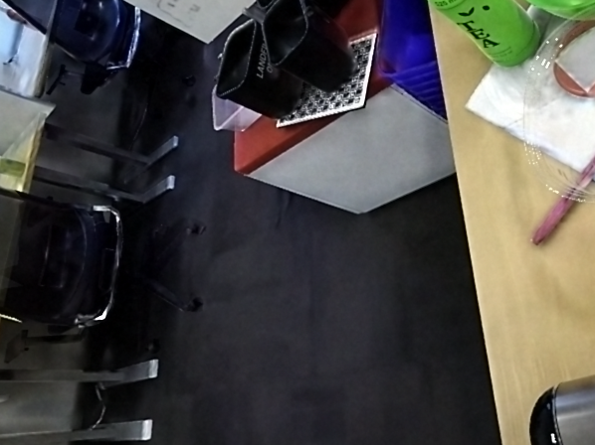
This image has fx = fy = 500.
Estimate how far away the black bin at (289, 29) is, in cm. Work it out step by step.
Physical span ≈ 24.4 cm
Edges: (268, 10), (348, 81)
Apparent span = √((348 − 268)² + (81 − 10)²) = 107 px
Distance = focal length × physical span ÷ apparent span = 500 × 24.4 ÷ 107 = 114.0 cm
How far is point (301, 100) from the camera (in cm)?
121.5
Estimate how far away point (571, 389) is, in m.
0.320
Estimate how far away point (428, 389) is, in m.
1.420
